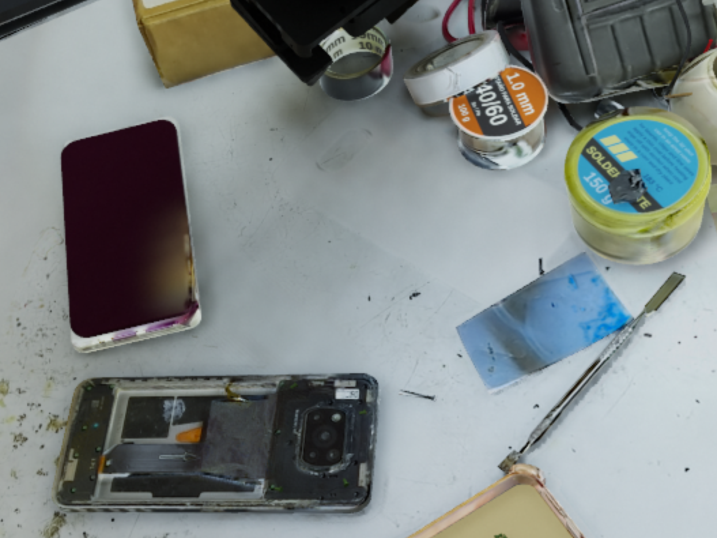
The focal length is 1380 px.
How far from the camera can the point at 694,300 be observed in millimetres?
711

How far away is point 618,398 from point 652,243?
0.084 metres

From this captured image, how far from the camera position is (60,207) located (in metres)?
0.822

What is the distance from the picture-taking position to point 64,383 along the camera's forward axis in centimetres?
74.8

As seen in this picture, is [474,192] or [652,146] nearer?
[652,146]

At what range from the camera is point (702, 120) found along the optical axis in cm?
73.1

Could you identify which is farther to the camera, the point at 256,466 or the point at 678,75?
the point at 678,75

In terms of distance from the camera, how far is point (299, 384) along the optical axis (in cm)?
71.1

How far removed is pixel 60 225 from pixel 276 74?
0.162 metres

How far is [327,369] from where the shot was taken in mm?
724

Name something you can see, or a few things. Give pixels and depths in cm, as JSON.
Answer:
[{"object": "disassembled phone", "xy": [117, 452], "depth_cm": 70.8}, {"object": "maroon phone", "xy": [110, 293], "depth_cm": 76.2}, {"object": "solder wire spool", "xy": [495, 119], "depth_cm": 76.6}]

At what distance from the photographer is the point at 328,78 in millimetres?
822

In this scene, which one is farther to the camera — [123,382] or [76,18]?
[76,18]

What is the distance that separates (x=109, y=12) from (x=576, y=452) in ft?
1.463

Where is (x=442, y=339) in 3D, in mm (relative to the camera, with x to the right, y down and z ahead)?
(44, 37, 723)

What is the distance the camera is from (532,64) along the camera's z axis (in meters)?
0.784

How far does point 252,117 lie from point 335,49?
0.066 metres

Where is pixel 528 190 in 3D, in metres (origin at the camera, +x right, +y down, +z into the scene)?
(0.095, -0.044, 0.771)
